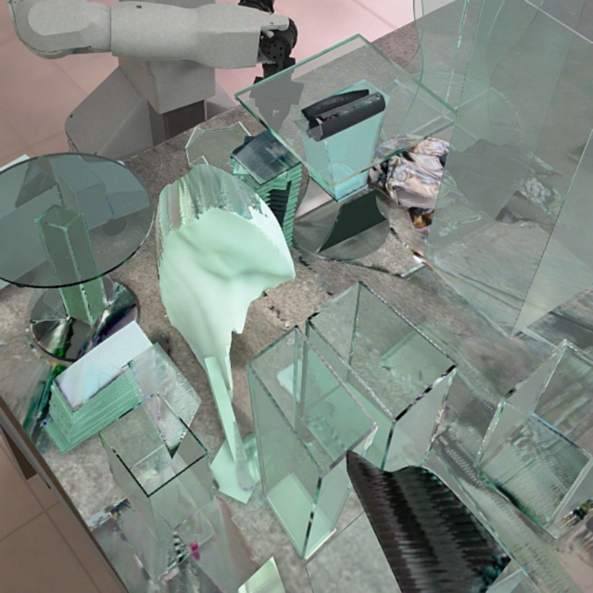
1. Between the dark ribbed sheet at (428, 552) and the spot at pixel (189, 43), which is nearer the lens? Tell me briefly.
The dark ribbed sheet at (428, 552) is closer.
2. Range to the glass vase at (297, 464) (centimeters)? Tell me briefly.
Approximately 103cm.
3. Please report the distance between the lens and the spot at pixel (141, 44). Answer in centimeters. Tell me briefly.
Its depth is about 157cm.
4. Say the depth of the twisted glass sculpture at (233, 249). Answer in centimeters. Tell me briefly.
Close to 130cm.
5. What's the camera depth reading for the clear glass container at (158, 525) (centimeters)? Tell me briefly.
Estimated at 120cm.
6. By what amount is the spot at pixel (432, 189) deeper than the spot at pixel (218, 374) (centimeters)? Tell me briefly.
My estimate is 29cm.
